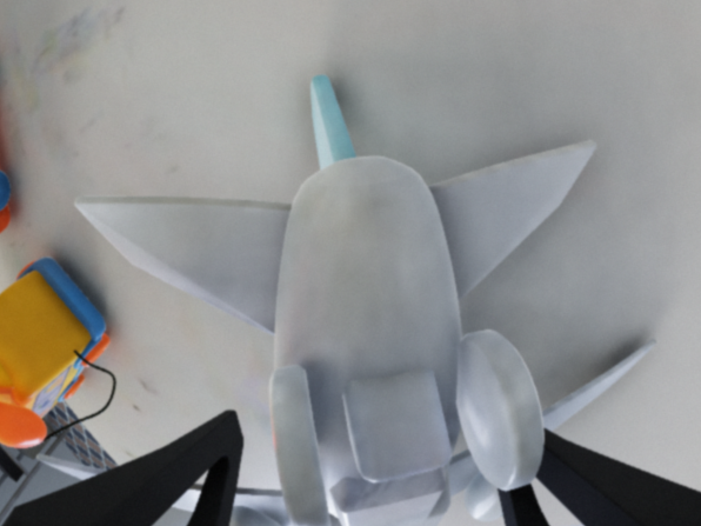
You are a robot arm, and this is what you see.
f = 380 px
Query: State whether the point at (51,323) appears left or right of the gripper.
Result: left
Query: What distance along the pointing axis separates the jaws from the point at (7,303)? (in mm) Digits only.
Result: 30
Query: Forward gap along the approach axis between gripper tips and the point at (51,323)? (in mm) Digits only.
Result: 43
Query: how much do we translate the arm in the plane normal to the approach direction to target the point at (7,303)
(in mm) Digits only. Positive means right and down.
Result: [-176, -27]
